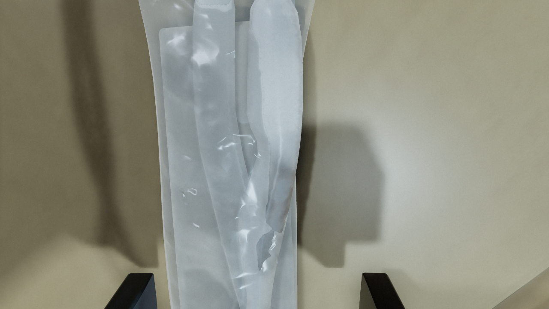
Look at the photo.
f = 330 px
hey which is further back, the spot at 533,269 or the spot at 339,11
the spot at 533,269
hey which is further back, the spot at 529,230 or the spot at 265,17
the spot at 529,230
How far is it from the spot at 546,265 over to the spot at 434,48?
about 9 cm
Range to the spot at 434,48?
about 10 cm
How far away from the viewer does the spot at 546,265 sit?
about 12 cm
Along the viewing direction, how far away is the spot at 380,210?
about 12 cm
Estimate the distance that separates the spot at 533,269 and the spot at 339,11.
about 12 cm
